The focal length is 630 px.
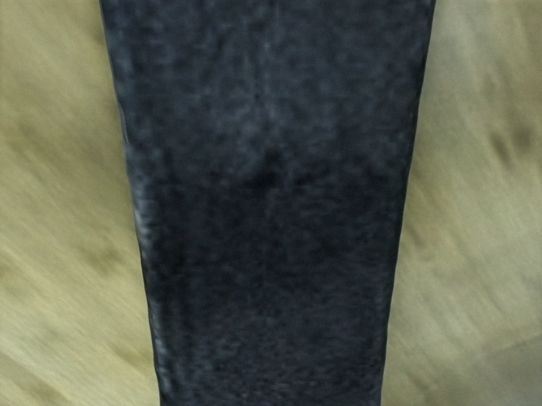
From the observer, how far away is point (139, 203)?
0.106 metres

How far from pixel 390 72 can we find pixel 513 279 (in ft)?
0.277

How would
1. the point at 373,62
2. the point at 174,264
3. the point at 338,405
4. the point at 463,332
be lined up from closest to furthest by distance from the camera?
the point at 373,62
the point at 174,264
the point at 338,405
the point at 463,332

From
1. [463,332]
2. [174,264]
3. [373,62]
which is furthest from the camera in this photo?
[463,332]

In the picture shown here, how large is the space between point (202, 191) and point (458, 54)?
57mm

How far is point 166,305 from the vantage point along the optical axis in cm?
11.9

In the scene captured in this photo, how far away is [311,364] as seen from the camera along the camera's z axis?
0.421ft

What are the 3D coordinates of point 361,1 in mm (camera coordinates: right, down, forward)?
(12, -27, 86)

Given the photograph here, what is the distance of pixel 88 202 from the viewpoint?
14.2 centimetres

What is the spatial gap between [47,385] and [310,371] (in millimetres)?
87

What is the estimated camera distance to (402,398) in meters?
0.180

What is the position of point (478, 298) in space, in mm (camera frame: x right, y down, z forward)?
(52, 24, 159)

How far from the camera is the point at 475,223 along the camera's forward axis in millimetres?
146

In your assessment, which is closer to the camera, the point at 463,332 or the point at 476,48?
the point at 476,48

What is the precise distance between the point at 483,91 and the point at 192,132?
0.206 ft

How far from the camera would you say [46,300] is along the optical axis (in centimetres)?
15.9

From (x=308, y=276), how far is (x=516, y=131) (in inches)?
2.18

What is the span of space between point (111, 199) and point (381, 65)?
74mm

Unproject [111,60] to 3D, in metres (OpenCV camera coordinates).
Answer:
(-0.023, -0.021, 0.093)

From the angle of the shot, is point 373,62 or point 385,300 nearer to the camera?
point 373,62

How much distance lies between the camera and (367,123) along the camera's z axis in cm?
9.7

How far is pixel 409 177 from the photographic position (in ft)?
0.454

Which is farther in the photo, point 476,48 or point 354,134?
point 476,48
